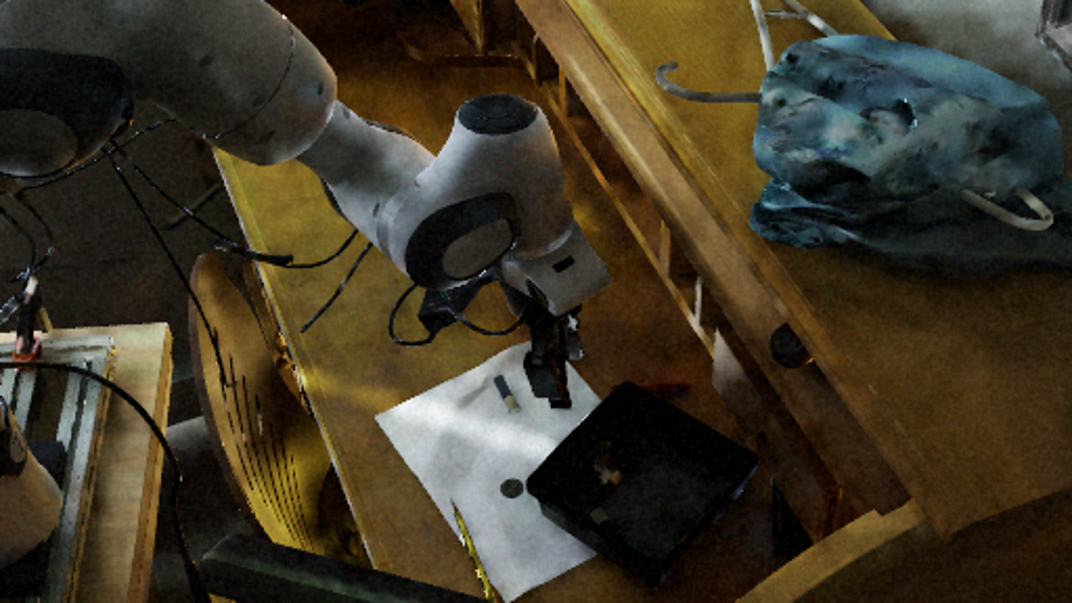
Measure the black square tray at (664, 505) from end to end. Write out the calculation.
Actual span ≈ 17.7 cm
Endpoints: (571, 431), (711, 529)
Span in pixels = √((711 − 571)² + (529 − 431)²) = 171 px
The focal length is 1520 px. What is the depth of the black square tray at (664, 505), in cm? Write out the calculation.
Distance from the camera = focal length × actual span / span in pixels = 1520 × 17.7 / 171 = 157.3 cm
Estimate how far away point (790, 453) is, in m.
1.31
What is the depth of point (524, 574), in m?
1.50
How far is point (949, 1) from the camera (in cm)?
135.3
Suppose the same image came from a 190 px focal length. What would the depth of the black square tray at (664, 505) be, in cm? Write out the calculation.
Distance from the camera = focal length × actual span / span in pixels = 190 × 17.7 / 171 = 19.7 cm
